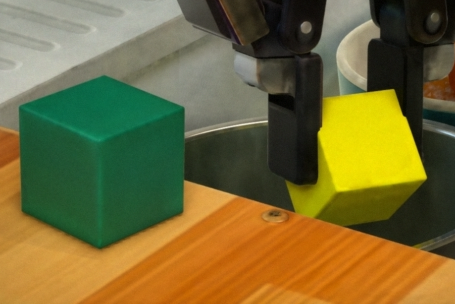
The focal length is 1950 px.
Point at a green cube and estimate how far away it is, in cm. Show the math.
Pixel: (79, 150)
Endpoints: (19, 162), (184, 162)
Size in pixels = 184 − 19 = 165 px
Physical size ≈ 4.1 cm
Depth = focal length × physical size ÷ size in pixels = 1950 × 4.1 ÷ 165 = 48.5 cm
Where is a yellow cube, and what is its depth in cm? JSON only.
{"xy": [355, 191], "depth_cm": 54.8}
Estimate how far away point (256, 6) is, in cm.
52.8
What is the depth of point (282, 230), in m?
0.484
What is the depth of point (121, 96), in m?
0.484
